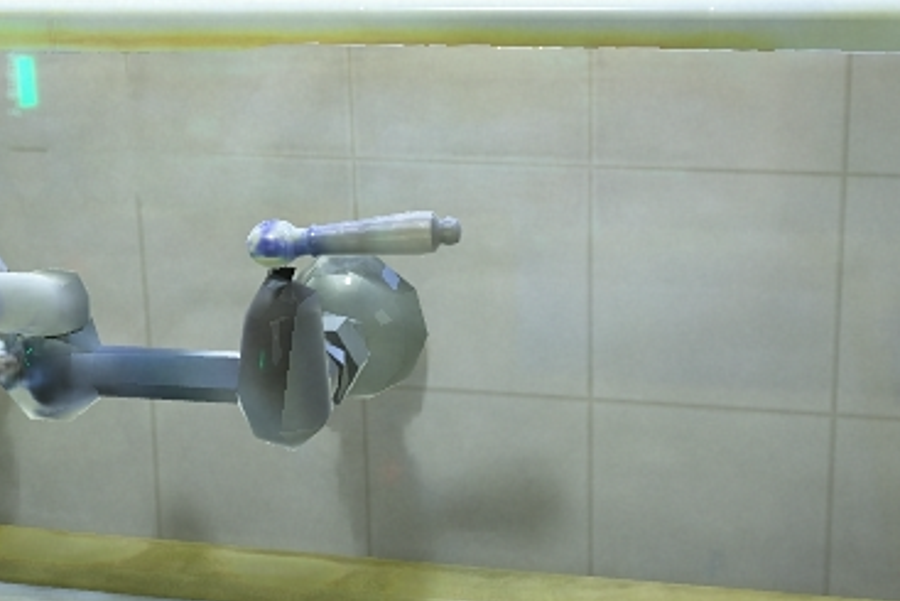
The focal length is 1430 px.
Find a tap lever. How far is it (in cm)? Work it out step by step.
Location: (366, 234)
Endpoints: (247, 245), (463, 231)
Apparent span = √((463 - 247)² + (245 - 231)²) = 216 px
Physical span ≈ 8.5 cm
Distance from the camera = focal length × physical span / apparent span = 1430 × 8.5 / 216 = 56.3 cm
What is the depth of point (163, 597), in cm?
70.6
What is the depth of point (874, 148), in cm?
60.7
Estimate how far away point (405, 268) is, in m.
0.665
